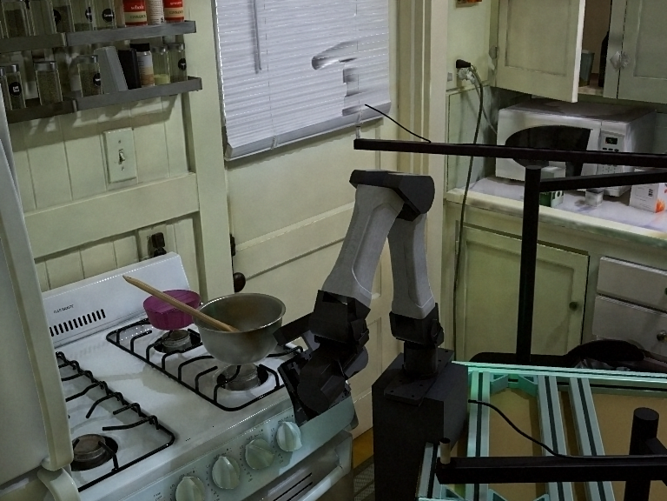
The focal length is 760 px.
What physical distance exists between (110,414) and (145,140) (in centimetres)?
65.4

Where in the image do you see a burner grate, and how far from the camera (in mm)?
(158, 426), 1302 mm

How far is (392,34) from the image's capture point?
8.086ft

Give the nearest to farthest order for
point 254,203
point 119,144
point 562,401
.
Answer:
point 562,401 → point 119,144 → point 254,203

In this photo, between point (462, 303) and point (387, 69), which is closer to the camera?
point (387, 69)

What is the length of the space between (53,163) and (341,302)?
2.522 ft

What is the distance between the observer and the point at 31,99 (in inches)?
60.13

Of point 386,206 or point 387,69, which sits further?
point 387,69

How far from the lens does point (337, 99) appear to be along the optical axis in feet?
7.55

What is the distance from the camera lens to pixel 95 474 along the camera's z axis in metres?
1.23

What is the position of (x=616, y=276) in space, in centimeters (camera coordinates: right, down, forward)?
(86.2, 7.8, 232.3)

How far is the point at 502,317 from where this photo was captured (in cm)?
268.6

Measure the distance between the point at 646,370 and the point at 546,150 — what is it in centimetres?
96.4

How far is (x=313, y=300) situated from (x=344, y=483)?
3.313 ft

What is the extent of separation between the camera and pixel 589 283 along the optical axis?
2416 mm

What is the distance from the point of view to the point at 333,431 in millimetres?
1446

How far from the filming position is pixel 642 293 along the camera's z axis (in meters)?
2.28

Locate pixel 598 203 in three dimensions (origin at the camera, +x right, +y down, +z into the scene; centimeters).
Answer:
(86.6, -15.5, 248.9)
